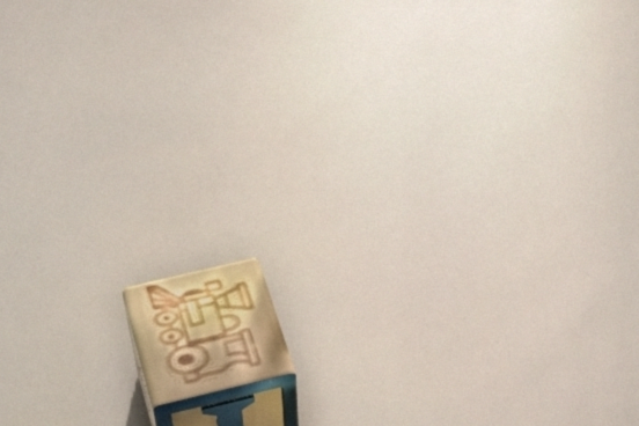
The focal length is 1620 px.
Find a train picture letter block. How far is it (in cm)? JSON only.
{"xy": [207, 405], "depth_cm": 31.1}
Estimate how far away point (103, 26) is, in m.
0.406
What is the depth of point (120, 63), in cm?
39.8
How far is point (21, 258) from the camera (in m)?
0.366
